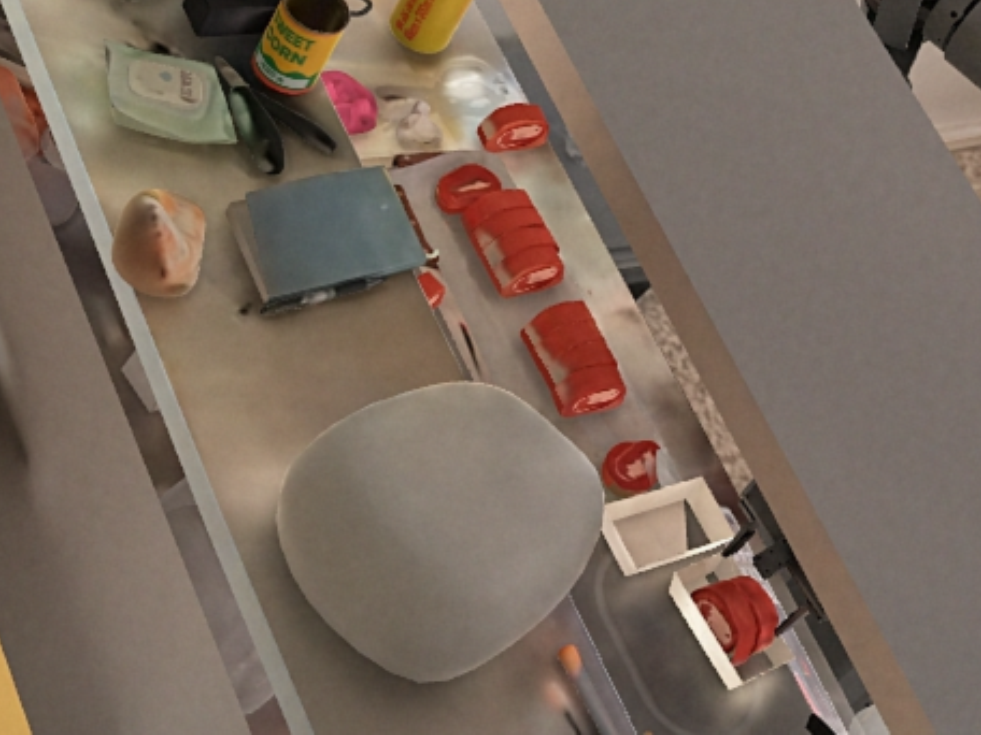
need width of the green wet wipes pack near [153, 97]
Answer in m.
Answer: 0.13
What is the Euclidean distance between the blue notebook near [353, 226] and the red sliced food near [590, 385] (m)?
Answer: 0.47
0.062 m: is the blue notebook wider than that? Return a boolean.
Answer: true
